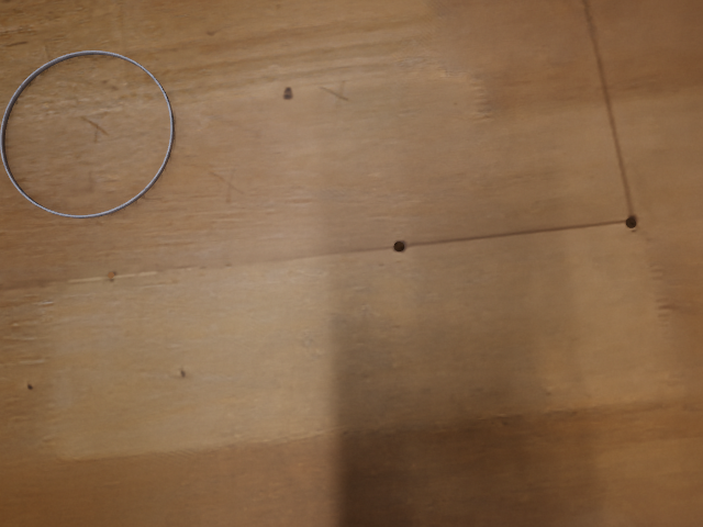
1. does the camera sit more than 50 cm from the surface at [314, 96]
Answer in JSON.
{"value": false}
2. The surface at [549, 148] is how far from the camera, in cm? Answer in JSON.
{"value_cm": 23.5}
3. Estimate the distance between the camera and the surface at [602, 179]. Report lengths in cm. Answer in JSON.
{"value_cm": 23.2}
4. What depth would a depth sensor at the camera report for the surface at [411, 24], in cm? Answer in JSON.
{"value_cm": 24.7}
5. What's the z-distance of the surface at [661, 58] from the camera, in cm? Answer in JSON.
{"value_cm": 23.9}
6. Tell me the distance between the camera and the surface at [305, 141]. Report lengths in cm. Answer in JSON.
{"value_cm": 24.2}
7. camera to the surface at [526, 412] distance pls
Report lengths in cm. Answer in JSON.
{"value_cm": 22.0}
